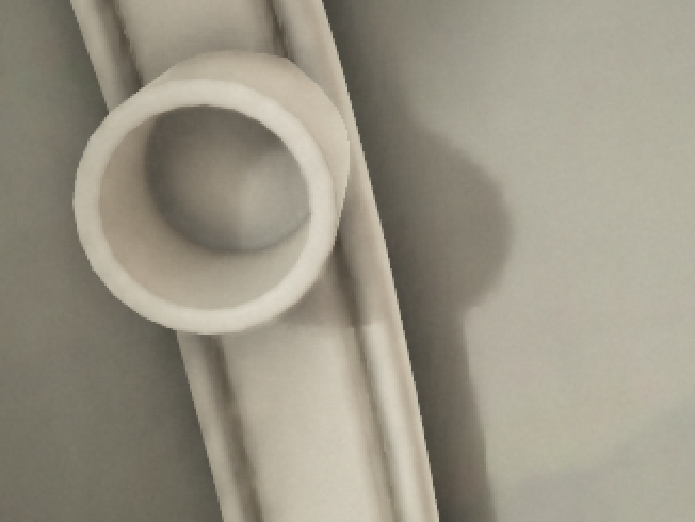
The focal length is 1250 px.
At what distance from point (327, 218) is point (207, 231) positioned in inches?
0.63

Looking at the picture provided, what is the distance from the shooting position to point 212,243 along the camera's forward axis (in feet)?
0.266

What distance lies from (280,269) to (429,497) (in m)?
0.026

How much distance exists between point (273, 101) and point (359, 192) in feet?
0.057

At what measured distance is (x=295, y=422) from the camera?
0.085 metres

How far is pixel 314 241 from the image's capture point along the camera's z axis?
2.65 inches

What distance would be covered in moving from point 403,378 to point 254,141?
0.064 feet

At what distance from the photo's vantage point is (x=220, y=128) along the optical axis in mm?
79

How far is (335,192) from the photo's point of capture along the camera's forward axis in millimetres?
67

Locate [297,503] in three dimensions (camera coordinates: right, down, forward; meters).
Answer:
(-0.003, 0.017, 0.086)

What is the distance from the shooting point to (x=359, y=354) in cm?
8.5

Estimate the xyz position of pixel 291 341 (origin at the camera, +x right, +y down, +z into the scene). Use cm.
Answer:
(-0.4, 0.5, 8.3)

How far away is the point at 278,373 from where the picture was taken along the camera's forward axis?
0.275 feet

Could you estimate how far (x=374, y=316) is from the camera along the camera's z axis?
83 mm

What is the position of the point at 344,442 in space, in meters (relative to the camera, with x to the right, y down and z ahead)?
(0.000, 0.012, 0.085)

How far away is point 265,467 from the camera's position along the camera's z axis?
0.086 metres
